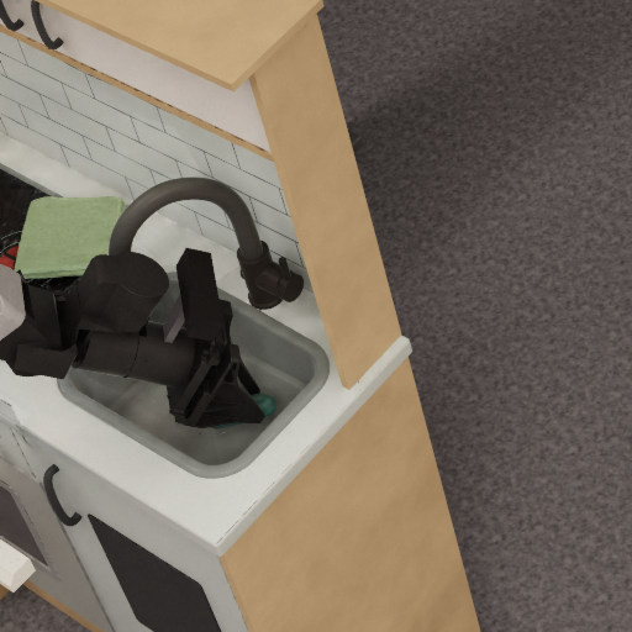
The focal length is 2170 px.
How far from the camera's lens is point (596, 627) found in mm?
2569

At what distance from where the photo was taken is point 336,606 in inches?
86.11

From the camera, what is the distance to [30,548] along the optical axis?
2.420 m

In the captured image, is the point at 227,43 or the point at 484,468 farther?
the point at 484,468

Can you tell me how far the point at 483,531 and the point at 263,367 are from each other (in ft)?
2.043

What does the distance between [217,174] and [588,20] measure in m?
1.304

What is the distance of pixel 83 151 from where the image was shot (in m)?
2.268

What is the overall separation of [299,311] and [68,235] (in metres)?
0.279

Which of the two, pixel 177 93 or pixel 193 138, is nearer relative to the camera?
pixel 177 93

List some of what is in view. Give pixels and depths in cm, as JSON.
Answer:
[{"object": "tap", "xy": [293, 286], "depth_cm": 208.7}]

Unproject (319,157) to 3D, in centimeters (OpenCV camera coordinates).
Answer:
(0.3, -13.5, 185.5)

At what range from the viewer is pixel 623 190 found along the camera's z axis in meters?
3.016

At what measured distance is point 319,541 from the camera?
2.109 metres

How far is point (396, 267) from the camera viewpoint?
3.008 m

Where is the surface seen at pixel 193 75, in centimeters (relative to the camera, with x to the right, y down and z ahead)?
(-10.4, -20.4, 184.2)

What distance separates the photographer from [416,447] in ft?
7.161

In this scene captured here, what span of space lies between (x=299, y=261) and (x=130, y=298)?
223 millimetres

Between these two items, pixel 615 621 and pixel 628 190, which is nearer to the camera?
pixel 615 621
